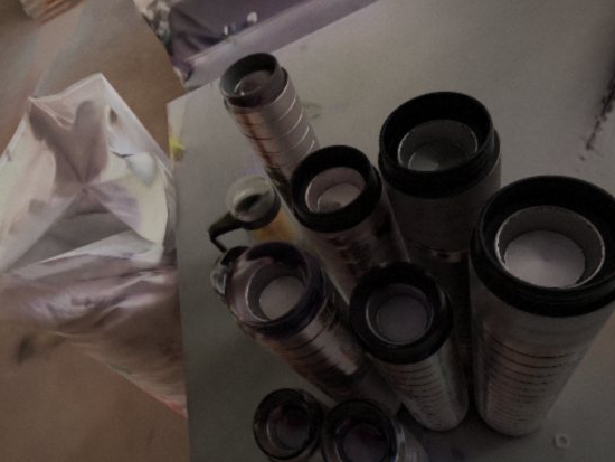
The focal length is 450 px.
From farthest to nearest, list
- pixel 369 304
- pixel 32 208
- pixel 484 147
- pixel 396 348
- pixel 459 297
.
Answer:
pixel 32 208 > pixel 459 297 > pixel 369 304 > pixel 396 348 > pixel 484 147

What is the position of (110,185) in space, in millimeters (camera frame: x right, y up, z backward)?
(-409, 95, -906)

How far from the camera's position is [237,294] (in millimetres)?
302

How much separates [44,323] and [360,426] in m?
0.634

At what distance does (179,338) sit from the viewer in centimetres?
87.5

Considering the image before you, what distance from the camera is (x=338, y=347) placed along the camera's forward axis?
0.326 metres

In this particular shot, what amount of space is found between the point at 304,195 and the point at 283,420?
23.6 cm

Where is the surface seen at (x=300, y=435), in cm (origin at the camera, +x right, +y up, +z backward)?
(-0.7, -19.2, -42.2)

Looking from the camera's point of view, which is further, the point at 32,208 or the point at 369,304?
the point at 32,208

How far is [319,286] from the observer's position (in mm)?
288

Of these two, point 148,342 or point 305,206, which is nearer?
point 305,206

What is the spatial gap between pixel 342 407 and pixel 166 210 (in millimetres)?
565

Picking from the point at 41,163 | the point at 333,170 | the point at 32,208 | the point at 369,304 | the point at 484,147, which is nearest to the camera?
the point at 484,147

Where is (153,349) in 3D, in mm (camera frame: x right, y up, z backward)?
(-304, -234, -874)

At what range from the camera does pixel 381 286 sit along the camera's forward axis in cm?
31.2

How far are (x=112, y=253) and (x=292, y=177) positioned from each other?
529 millimetres

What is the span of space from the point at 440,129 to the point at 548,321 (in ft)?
0.418

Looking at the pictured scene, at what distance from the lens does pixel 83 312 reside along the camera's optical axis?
741mm

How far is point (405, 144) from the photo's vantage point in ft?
0.899

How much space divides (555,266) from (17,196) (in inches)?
41.31

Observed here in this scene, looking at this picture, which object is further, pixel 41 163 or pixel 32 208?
pixel 41 163

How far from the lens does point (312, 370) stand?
33.6cm

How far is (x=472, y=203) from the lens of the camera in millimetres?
252
